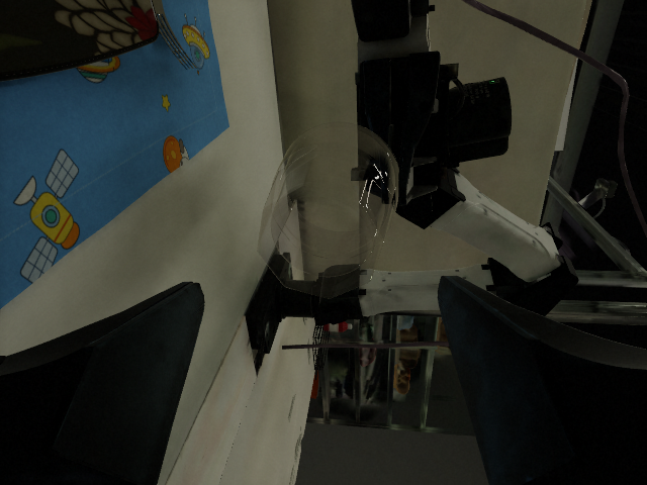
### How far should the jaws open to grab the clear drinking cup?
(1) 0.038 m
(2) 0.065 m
2

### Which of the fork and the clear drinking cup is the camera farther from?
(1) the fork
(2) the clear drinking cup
1

